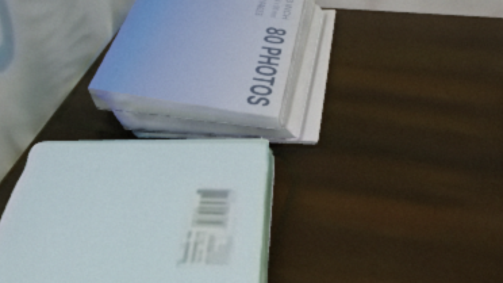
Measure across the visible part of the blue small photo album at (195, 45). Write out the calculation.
True size ≈ 12.1 cm
Endpoints: (117, 34), (294, 59)
Size in pixels = √((294 - 117)² + (59 - 34)²) = 179 px
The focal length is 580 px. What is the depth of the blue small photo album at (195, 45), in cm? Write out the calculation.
Distance = focal length × true size / size in pixels = 580 × 12.1 / 179 = 39.2 cm
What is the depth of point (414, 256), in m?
0.295
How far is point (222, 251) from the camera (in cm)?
29.3
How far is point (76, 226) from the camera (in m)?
0.313
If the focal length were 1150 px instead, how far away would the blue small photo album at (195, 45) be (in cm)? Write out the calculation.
Distance = focal length × true size / size in pixels = 1150 × 12.1 / 179 = 77.7 cm
